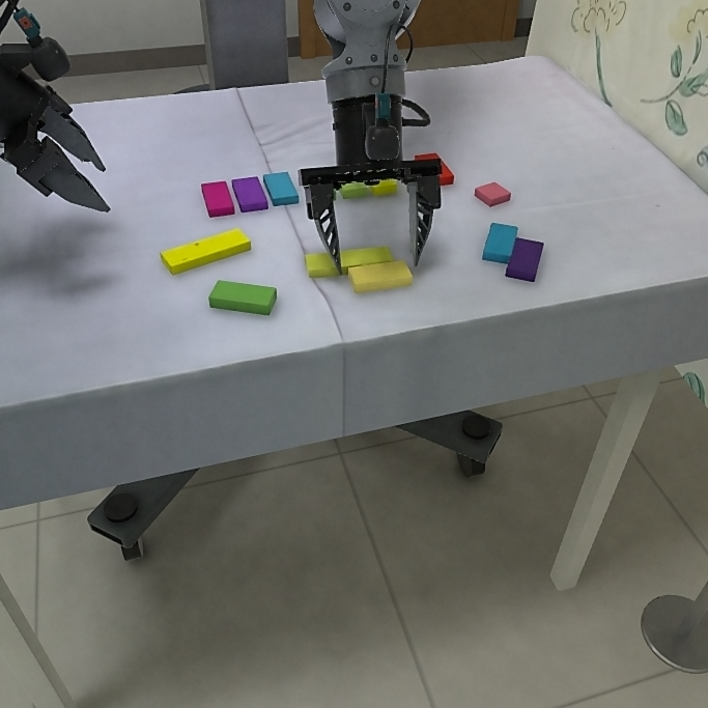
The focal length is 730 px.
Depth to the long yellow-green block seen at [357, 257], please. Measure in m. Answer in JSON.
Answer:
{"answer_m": 0.768}
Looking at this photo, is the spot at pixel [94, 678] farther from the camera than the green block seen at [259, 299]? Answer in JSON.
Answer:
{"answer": true}
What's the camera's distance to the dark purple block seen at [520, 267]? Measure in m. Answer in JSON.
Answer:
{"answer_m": 0.759}
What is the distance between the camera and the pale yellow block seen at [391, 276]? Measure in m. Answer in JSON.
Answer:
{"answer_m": 0.743}
